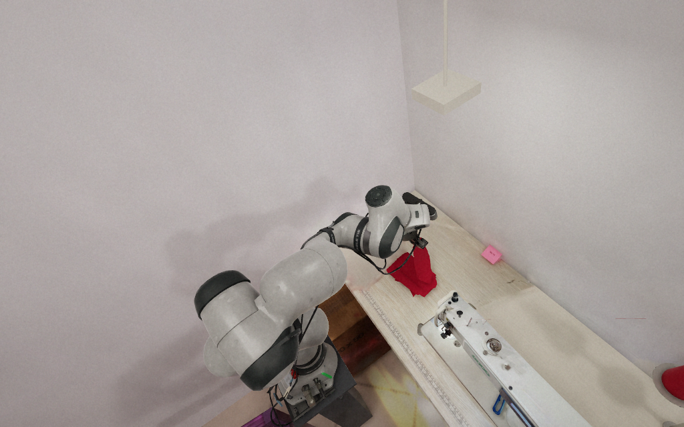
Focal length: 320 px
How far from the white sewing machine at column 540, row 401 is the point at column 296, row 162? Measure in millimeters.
~955 mm.
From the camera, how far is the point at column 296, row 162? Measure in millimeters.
~1114 mm.
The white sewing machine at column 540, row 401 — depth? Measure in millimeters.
~761 mm.
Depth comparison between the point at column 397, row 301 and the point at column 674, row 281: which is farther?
The point at column 397, row 301.
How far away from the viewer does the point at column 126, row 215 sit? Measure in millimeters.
~915 mm.
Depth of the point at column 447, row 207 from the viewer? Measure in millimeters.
~1395 mm.
